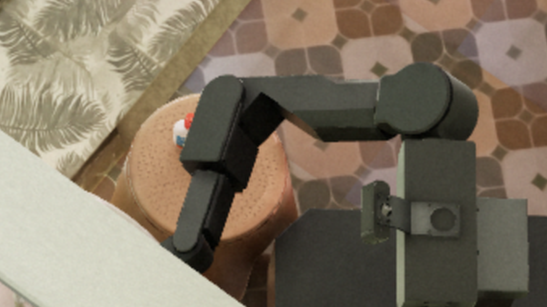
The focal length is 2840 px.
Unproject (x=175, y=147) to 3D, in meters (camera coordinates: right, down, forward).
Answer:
(-0.180, -0.010, 5.226)

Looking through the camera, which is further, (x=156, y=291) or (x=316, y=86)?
(x=316, y=86)

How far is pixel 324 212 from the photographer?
5.31 meters

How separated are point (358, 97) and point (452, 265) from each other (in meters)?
0.34

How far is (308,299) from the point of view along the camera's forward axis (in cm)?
525.6

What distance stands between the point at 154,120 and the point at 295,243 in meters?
0.35

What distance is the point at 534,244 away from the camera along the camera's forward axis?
5320 millimetres

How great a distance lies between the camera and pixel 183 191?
520.0 centimetres

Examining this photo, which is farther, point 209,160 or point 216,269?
point 216,269

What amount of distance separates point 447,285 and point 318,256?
976 mm

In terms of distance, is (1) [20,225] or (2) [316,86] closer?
(1) [20,225]

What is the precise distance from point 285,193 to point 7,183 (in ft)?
3.95

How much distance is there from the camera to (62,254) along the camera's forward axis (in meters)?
4.10

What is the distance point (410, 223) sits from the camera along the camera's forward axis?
434.7cm

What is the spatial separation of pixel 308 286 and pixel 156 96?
587mm

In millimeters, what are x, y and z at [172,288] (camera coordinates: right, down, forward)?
(-146, 195, 4101)

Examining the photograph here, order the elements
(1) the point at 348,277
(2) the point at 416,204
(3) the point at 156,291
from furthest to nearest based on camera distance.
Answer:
1. (1) the point at 348,277
2. (2) the point at 416,204
3. (3) the point at 156,291

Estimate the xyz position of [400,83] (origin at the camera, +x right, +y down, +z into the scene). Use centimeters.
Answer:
(19.9, -11.1, 445.2)

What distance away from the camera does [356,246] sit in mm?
5295

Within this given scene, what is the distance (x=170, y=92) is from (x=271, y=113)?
100.8 centimetres

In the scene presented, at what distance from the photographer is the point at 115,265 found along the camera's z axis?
4104 mm

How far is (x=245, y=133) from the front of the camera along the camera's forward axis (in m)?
4.63

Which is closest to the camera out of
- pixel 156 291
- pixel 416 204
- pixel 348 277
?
pixel 156 291
